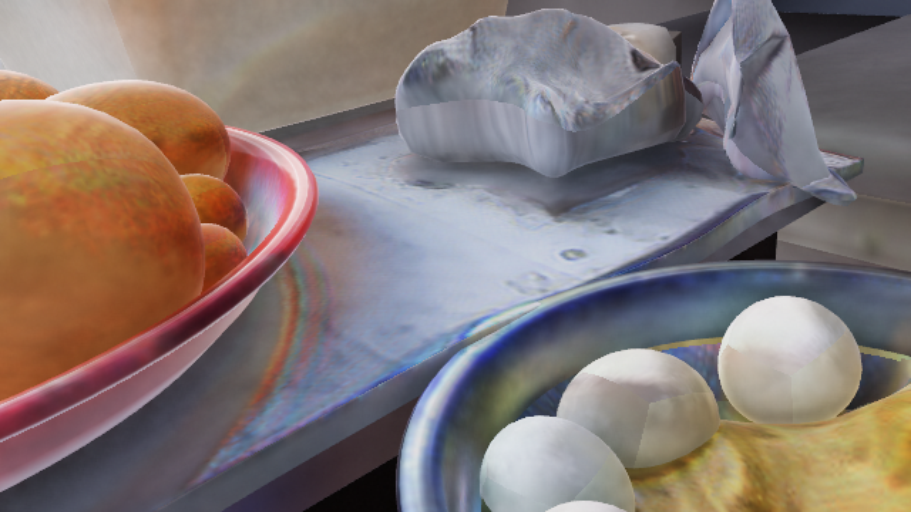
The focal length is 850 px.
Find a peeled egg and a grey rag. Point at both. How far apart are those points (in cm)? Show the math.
Peeled egg: at (636, 418), depth: about 26.2 cm
Grey rag: at (511, 110), depth: about 41.5 cm
Difference across the image: about 12.5 cm
Depth difference = 41.5 - 26.2 = 15.3 cm
Total distance = sqrt(difference across the image^2 + depth difference^2) = sqrt(12.5^2 + 15.3^2) = 19.8 cm
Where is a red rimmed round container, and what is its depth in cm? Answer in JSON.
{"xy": [97, 386], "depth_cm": 20.2}
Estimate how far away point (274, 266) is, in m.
0.260
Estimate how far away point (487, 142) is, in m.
0.444
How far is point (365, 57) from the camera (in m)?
0.563
